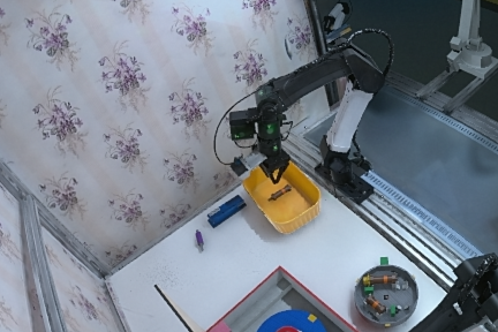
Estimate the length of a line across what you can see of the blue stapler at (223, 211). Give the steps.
Actual size ≈ 12.9 cm
Endpoints: (208, 222), (243, 199)
Size in the image = √((243 − 208)² + (222 − 199)²) = 42 px
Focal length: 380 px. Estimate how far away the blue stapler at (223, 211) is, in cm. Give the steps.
Distance = focal length × actual size ÷ size in the image = 380 × 12.9 ÷ 42 = 116.7 cm
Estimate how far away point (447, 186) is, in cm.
95.6
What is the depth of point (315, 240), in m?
1.014
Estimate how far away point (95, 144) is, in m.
1.010
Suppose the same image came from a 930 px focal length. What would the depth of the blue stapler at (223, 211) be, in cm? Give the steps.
Distance = focal length × actual size ÷ size in the image = 930 × 12.9 ÷ 42 = 285.6 cm
